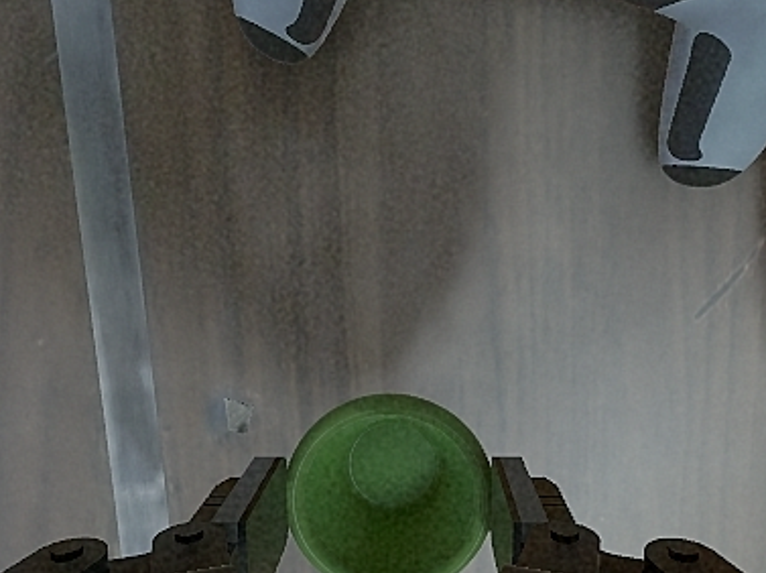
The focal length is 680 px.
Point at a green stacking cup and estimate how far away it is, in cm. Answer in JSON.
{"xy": [368, 494], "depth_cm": 18.6}
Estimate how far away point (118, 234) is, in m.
0.22
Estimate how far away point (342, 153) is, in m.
0.21
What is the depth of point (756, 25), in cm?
16.9
